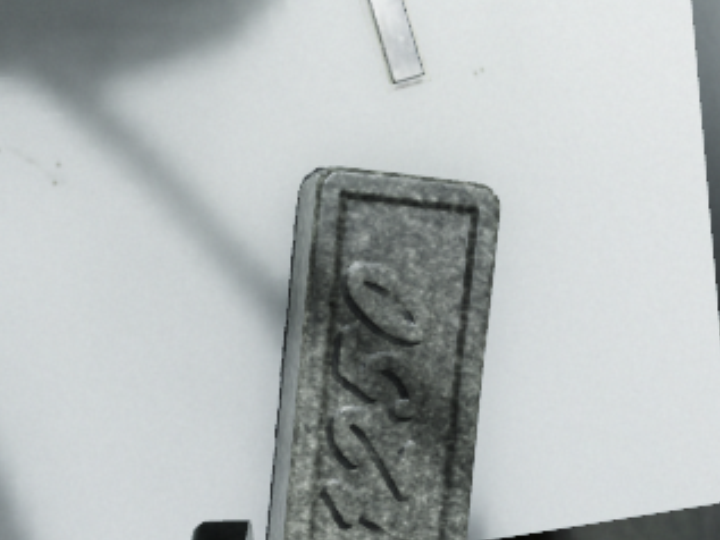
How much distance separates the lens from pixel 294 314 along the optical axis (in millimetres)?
382

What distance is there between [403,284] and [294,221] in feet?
0.135

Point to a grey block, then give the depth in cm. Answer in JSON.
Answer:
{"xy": [419, 296], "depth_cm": 37.3}

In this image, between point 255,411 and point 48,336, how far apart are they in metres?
0.060

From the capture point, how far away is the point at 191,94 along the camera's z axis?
38.9 centimetres

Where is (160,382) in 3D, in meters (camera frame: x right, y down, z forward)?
(-0.055, 0.031, 0.387)

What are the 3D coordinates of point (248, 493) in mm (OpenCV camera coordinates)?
(-31, 63, 392)

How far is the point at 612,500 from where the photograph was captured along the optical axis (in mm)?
411

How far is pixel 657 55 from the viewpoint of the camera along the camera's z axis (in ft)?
1.357

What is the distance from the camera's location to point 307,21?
395mm

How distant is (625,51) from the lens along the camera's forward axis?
16.21 inches

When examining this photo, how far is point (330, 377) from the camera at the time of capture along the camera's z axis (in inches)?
14.50

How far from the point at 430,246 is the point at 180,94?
81mm

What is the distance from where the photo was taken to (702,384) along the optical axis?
41.6cm
